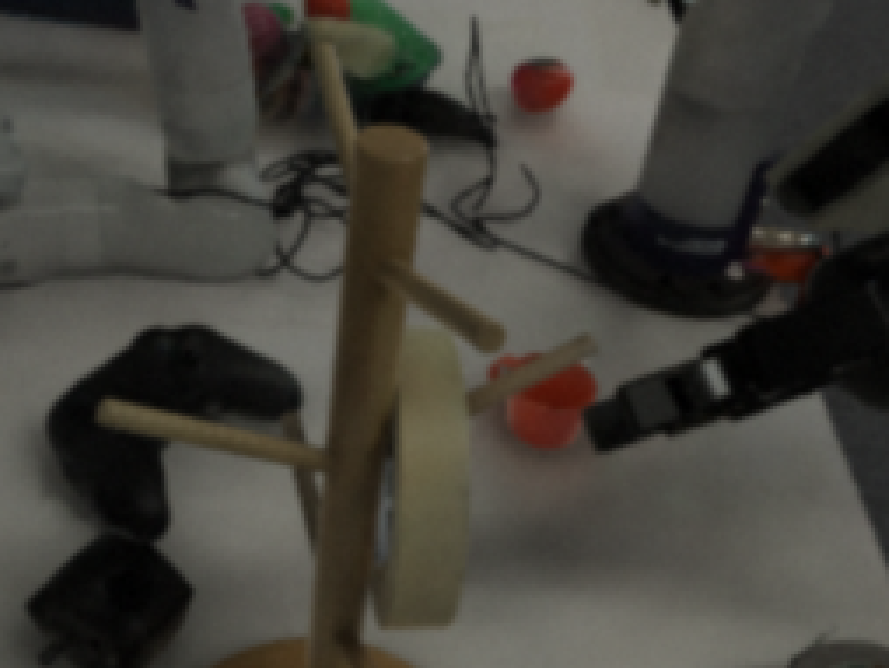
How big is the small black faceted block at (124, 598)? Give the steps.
Physical size: about 7.1 cm
Endpoints: (63, 660), (167, 556)
Apparent size = sqrt((167 - 63)^2 + (660 - 556)^2) = 147 px
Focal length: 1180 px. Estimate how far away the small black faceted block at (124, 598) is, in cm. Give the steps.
Depth = focal length * physical size / apparent size = 1180 * 7.1 / 147 = 57.0 cm
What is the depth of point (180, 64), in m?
0.776
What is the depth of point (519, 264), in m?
0.949
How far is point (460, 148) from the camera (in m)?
1.097
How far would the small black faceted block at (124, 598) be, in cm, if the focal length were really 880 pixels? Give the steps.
Depth = focal length * physical size / apparent size = 880 * 7.1 / 147 = 42.5 cm
